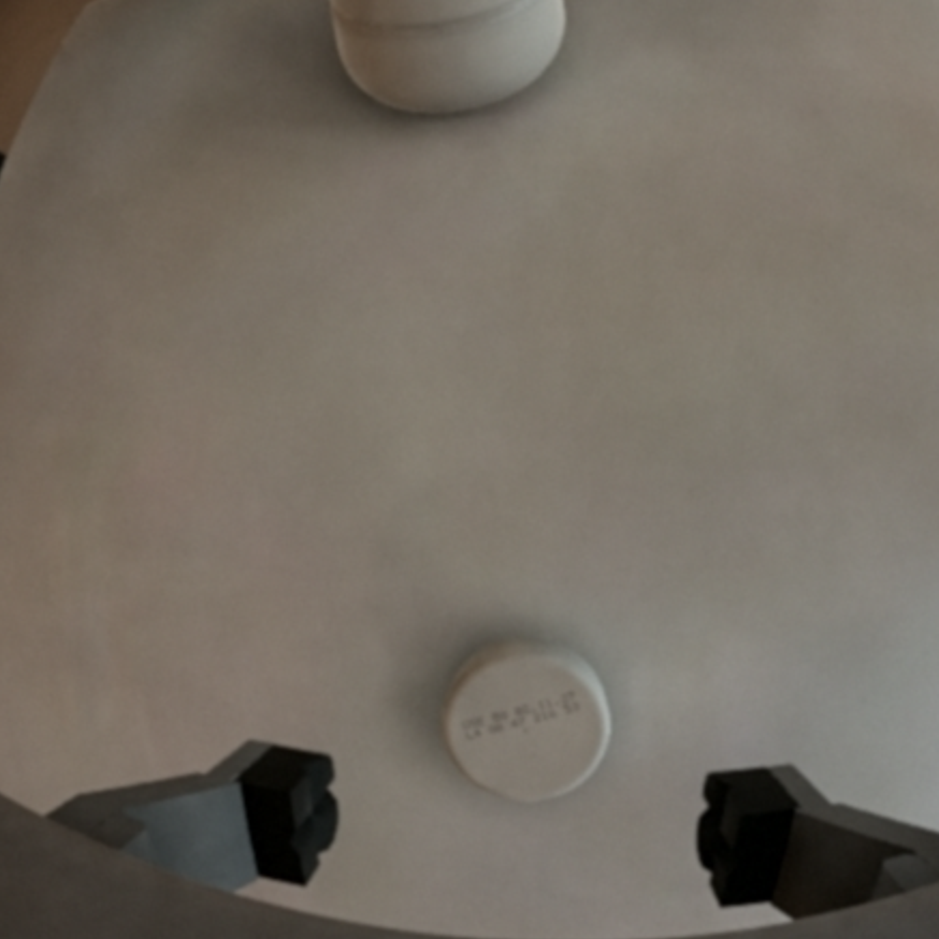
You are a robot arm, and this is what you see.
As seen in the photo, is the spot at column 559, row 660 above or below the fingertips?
Above.
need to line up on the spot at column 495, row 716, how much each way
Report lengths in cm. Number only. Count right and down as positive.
(-0.6, -0.3)
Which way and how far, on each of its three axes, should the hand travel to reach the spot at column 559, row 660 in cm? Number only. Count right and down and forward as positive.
(+0.8, -1.6, +3.4)
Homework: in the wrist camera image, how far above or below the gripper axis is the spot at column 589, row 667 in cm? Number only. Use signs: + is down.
-1.1
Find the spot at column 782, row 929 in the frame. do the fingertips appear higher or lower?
Higher.
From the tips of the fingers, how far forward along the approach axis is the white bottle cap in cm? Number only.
3.4
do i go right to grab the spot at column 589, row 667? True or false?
True.
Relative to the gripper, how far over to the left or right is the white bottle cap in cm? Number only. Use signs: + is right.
+0.6
